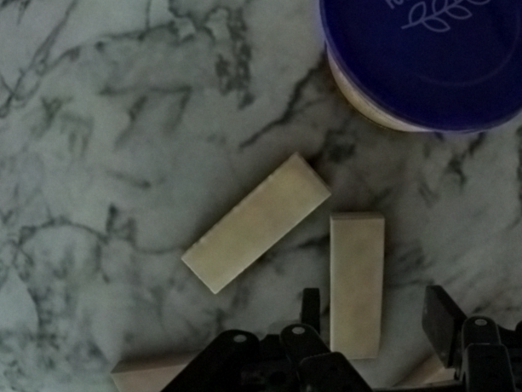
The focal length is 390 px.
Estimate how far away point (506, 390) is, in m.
0.08
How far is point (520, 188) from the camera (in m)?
0.19
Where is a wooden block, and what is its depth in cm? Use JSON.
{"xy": [358, 303], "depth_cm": 18.5}
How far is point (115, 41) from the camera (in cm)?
18.1
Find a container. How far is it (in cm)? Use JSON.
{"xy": [450, 18], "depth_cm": 11.8}
